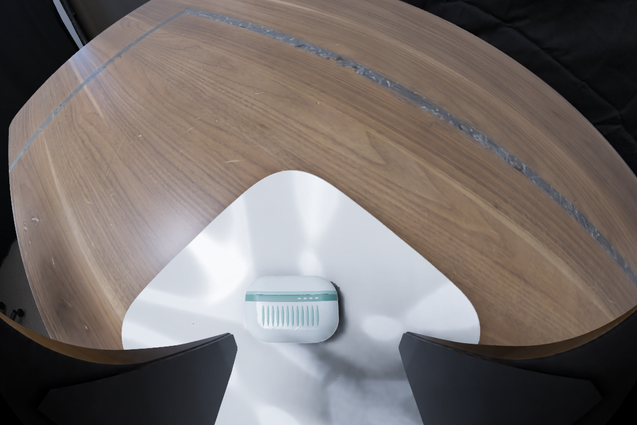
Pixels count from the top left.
Q1. Which is nearer to the fingertips of the gripper, the white earbud case at (273, 311) or pixel (184, 62)?
(a) the white earbud case at (273, 311)
(b) pixel (184, 62)
A1. (a)

Q2. Measure how far pixel (537, 172) is from the gripper's fingertips.
(a) 9.0 centimetres
(b) 16.5 centimetres
(c) 4.9 centimetres
(d) 30.2 centimetres
A2. (d)

Q3. How far does the arm still need to advance before the fingertips are even with pixel (142, 136)?
(a) 9.9 centimetres
(b) 17.7 centimetres
A3. (b)

Q4. sideways move needed to align with pixel (142, 136)?
(a) right: 19.3 centimetres
(b) left: 19.3 centimetres
A4. (b)

Q5. vertical gripper-frame offset to pixel (142, 136)?
(a) down: 6.8 centimetres
(b) up: 6.8 centimetres
A5. (b)

